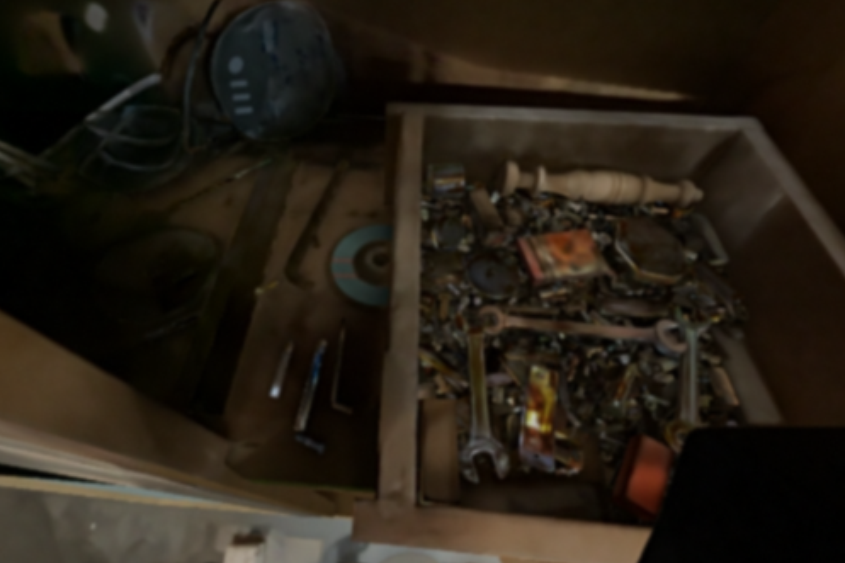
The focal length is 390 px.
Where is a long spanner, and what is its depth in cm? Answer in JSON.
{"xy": [621, 334], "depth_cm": 29.2}
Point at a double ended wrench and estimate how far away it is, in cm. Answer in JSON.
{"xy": [669, 432], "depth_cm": 25.9}
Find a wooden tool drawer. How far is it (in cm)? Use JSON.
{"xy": [810, 269], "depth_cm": 26.4}
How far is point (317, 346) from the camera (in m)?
0.341
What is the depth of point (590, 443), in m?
0.280
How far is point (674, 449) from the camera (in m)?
0.254
